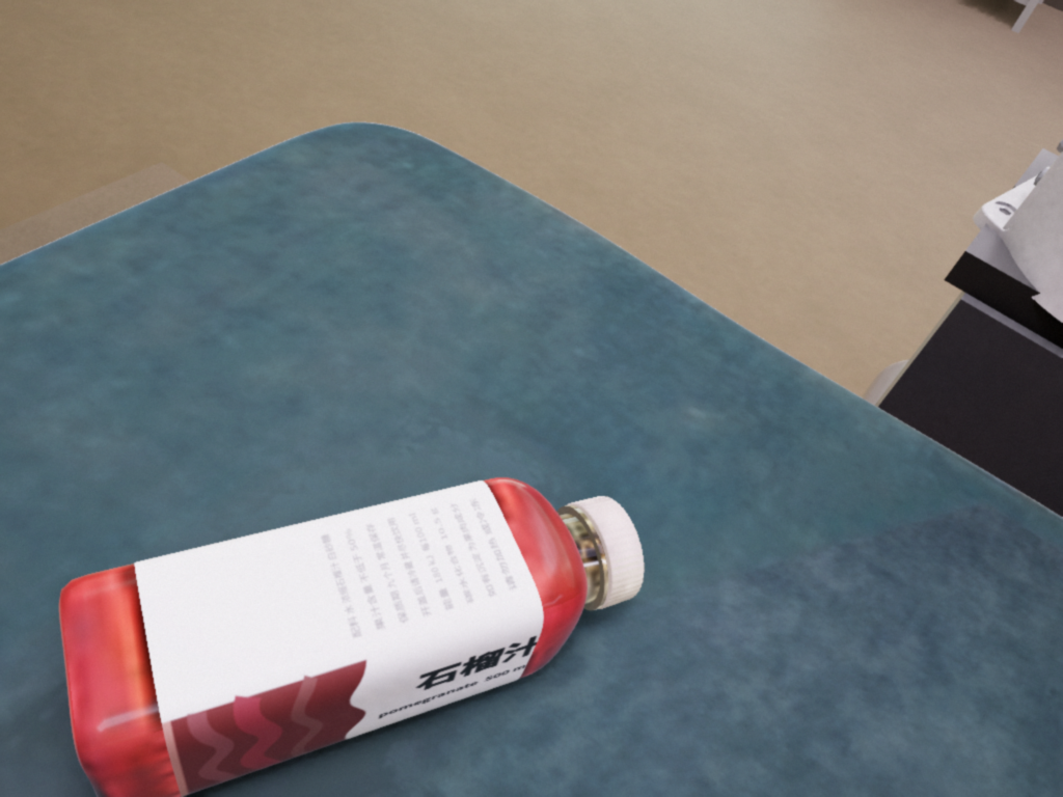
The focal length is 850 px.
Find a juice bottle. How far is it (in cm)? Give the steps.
Pixel: (466, 593)
Endpoints: (68, 700), (608, 572)
Size in pixels = √((608 - 68)² + (700 - 572)²) = 555 px
Real size ≈ 16.6 cm
Distance = focal length × real size / size in pixels = 850 × 16.6 / 555 = 25.4 cm
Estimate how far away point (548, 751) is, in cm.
29.4
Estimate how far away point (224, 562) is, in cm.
25.2
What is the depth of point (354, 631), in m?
0.246
